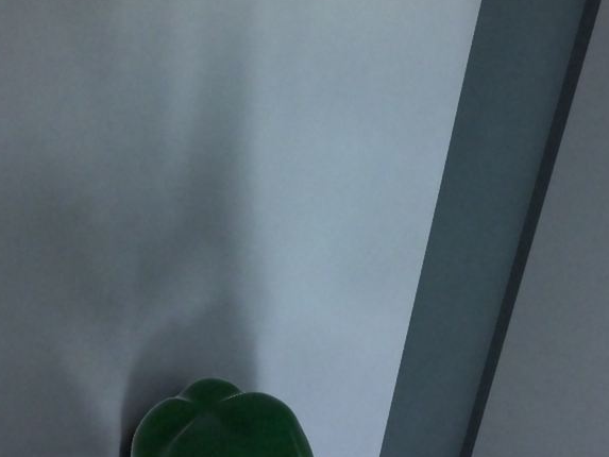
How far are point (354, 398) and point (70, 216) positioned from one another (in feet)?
0.738

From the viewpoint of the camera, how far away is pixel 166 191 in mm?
152

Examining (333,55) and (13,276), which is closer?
(13,276)

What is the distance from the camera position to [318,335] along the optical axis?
0.247m

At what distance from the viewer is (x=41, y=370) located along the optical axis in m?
0.134

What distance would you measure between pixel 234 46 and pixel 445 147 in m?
0.186

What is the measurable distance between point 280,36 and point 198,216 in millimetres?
70

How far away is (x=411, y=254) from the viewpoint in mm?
311

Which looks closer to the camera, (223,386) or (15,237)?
(15,237)

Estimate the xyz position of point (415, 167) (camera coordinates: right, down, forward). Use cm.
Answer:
(6.3, -3.5, 28.3)

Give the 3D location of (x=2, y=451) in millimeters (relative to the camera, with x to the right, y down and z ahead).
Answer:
(-85, 63, 130)

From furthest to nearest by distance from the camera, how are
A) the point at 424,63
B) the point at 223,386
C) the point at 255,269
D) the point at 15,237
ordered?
the point at 424,63 > the point at 255,269 > the point at 223,386 > the point at 15,237

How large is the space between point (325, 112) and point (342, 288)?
0.311 feet

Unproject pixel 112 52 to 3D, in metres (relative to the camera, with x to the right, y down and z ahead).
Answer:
(-0.051, -0.047, 0.128)

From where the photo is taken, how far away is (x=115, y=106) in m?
0.132

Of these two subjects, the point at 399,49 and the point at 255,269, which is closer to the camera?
the point at 255,269

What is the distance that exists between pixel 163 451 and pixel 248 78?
0.124 m

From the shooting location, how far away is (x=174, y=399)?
0.157m

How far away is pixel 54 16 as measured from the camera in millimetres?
115

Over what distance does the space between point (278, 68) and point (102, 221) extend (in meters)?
0.085

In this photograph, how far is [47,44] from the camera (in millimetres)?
115

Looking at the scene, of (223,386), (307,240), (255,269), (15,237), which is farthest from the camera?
(307,240)

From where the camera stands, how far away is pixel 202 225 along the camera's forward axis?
0.168 meters
